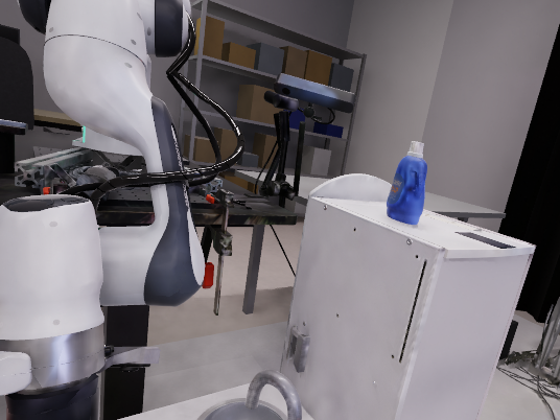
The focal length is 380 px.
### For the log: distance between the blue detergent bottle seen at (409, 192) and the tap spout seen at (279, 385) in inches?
13.3

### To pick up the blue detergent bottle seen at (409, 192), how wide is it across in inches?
2.2

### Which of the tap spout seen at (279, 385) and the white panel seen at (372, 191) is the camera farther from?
white panel

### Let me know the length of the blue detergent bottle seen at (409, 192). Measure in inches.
4.1

